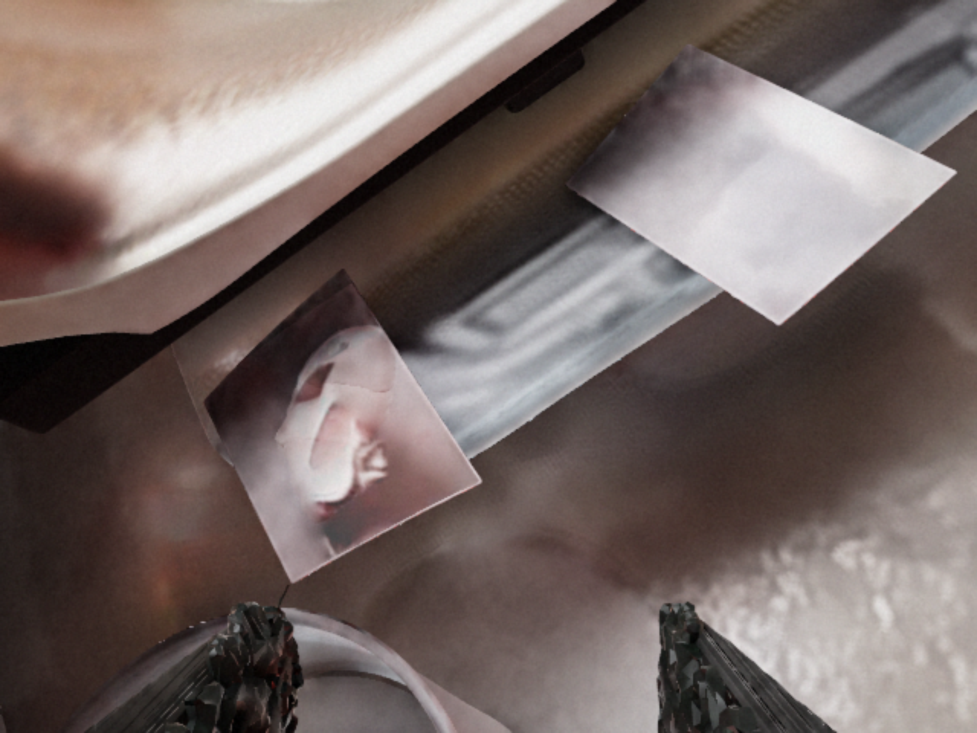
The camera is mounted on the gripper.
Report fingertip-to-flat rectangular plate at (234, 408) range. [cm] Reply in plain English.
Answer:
The straight-line distance between the gripper tips and the flat rectangular plate at (234, 408) is 35.1 centimeters.
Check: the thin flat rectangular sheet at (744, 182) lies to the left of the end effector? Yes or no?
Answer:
No.
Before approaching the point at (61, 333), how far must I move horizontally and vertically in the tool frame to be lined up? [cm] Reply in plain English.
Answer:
The sideways and vertical offset from the gripper's axis to the point at (61, 333) is 14.9 centimeters to the left and 4.0 centimeters down.
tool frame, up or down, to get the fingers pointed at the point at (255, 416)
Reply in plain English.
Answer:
In the end effector's frame, the vertical direction toward the point at (255, 416) is down.
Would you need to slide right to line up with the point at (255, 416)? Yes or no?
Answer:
No.
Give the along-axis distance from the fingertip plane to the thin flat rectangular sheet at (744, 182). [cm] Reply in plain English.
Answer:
Ignoring sideways offset, the thin flat rectangular sheet at (744, 182) is ahead of the fingertips along the approach axis by 31.2 centimeters.
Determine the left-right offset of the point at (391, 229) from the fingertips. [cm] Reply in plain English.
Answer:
Lining my fingers up with the point at (391, 229) takes a sideways move of 5.3 centimeters to the left.
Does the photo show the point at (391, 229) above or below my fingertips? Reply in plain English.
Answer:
In the photo, the point at (391, 229) is above the fingertips.
